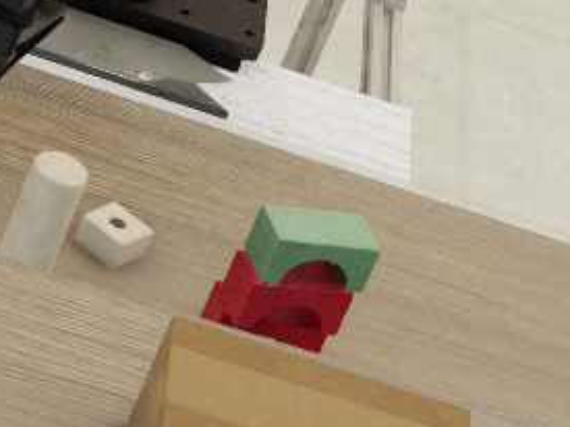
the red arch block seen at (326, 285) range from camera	2.51 m
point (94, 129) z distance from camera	2.67 m
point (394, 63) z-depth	2.92 m
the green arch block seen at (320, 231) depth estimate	2.49 m
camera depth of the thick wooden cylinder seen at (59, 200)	2.44 m
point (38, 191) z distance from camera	2.44 m
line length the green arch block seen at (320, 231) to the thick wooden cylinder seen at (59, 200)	0.15 m
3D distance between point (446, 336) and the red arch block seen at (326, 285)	0.14 m
